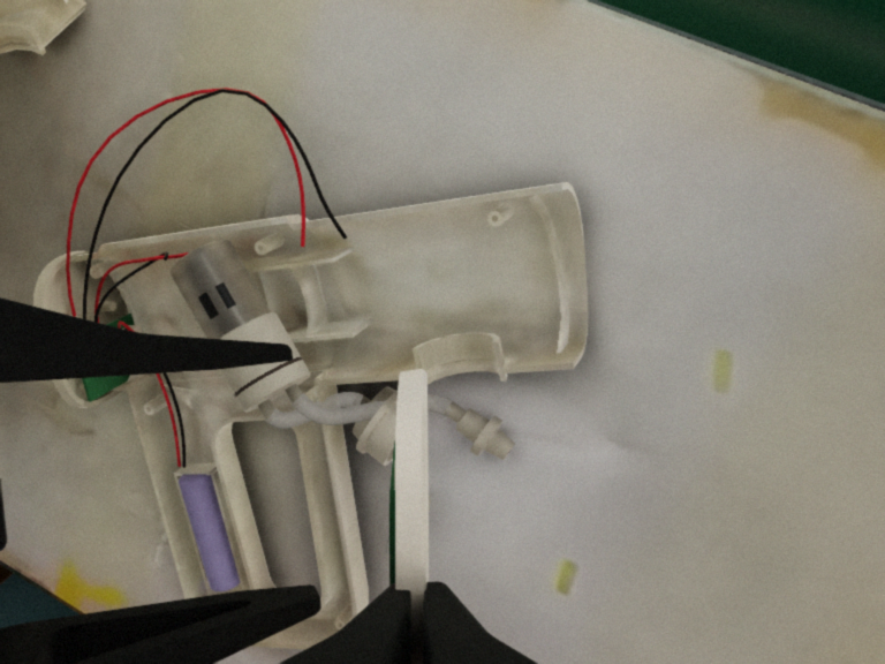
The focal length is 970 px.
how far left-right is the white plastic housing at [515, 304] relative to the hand 1.1 inches right.
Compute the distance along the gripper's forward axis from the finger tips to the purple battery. 8.9 inches.
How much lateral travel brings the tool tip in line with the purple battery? 3.6 inches left.
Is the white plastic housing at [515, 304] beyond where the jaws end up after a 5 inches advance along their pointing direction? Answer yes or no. Yes.
